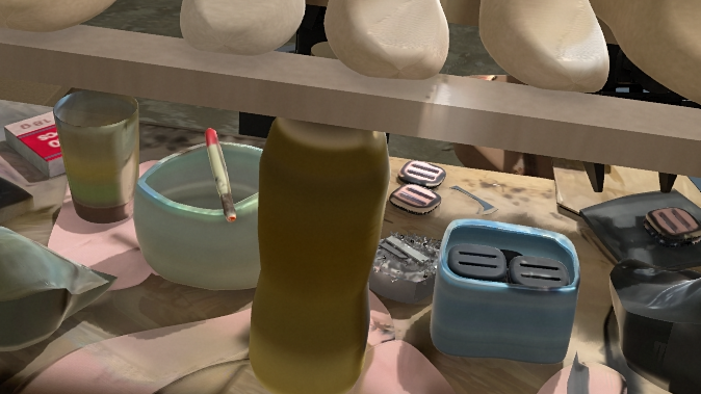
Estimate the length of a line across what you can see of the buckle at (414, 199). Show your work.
Physical span ≈ 4.5 cm
Edges: (393, 192), (436, 206)
Span in the image = √((436 − 393)² + (206 − 192)²) = 45 px
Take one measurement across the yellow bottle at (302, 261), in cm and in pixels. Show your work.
Physical span ≈ 7.4 cm
Edges: (260, 256), (371, 271)
Span in the image = √((371 − 260)² + (271 − 256)²) = 112 px
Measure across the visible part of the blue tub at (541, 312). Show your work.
Physical span ≈ 10.3 cm
Edges: (434, 283), (577, 301)
Span in the image = √((577 − 434)² + (301 − 283)²) = 144 px
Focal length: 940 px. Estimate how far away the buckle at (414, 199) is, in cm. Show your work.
Distance = focal length × physical span ÷ span in the image = 940 × 4.5 ÷ 45 = 94.0 cm
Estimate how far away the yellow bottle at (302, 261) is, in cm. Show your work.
Distance = focal length × physical span ÷ span in the image = 940 × 7.4 ÷ 112 = 62.1 cm
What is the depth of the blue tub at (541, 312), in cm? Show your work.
Distance = focal length × physical span ÷ span in the image = 940 × 10.3 ÷ 144 = 67.2 cm
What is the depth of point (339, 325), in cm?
62.5
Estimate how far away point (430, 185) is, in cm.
92.2
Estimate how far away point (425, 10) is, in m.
0.530
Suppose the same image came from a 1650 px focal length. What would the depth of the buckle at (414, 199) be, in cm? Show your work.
Distance = focal length × physical span ÷ span in the image = 1650 × 4.5 ÷ 45 = 165.0 cm
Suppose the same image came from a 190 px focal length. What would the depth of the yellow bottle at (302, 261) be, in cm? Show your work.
Distance = focal length × physical span ÷ span in the image = 190 × 7.4 ÷ 112 = 12.6 cm
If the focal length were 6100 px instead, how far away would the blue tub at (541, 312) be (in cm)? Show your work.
Distance = focal length × physical span ÷ span in the image = 6100 × 10.3 ÷ 144 = 436.3 cm
